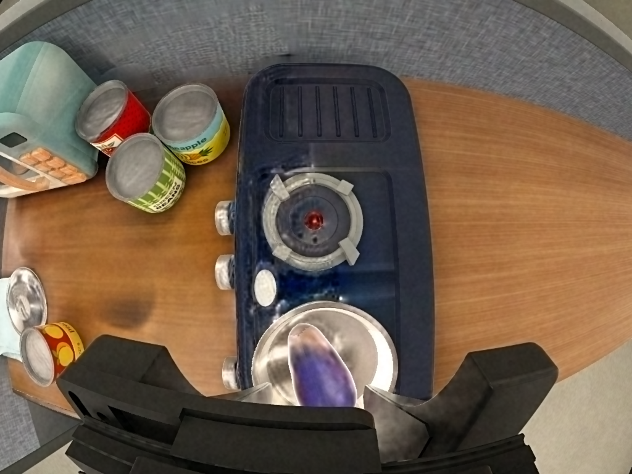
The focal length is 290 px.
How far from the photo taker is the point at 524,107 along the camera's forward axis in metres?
0.301

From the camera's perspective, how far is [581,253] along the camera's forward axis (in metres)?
0.278

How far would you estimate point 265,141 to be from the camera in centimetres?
22.4

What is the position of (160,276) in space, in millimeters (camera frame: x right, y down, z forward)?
(-150, 38, 249)

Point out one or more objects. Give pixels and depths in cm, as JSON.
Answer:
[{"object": "silver metal pot lid", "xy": [26, 297], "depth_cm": 22.2}, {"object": "purple toy eggplant", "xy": [311, 363], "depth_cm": 16.4}]

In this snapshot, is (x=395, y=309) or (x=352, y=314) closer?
(x=352, y=314)

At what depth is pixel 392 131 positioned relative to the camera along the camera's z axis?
0.232 m

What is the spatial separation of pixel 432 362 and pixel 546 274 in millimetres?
202

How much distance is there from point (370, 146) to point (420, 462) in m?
0.227

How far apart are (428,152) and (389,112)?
0.073 m

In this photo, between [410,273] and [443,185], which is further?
[443,185]

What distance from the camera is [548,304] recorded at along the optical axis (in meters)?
0.266

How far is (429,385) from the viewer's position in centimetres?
20.5

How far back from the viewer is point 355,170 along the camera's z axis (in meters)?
0.228

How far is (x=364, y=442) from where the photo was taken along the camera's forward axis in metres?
0.033

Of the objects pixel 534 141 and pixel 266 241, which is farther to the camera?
pixel 534 141

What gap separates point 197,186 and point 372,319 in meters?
0.201

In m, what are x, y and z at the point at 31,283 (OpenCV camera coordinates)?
(-0.350, 0.057, 0.228)
